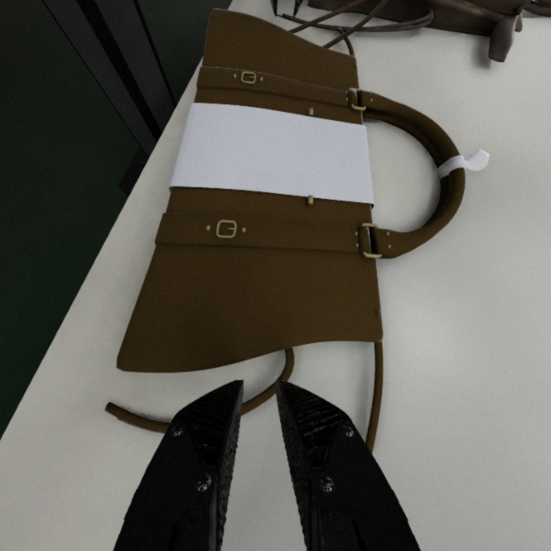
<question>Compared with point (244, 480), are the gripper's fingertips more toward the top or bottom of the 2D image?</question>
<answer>top</answer>
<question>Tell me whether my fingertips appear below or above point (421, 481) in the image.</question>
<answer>above</answer>
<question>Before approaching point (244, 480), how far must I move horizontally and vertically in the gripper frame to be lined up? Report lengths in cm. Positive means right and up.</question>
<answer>[-1.2, -9.1]</answer>
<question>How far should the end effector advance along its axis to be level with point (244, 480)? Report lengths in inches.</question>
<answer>1.1</answer>
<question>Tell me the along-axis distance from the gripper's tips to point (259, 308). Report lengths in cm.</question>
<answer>2.0</answer>
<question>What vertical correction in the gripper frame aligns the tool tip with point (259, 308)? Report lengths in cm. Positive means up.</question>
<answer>4.9</answer>
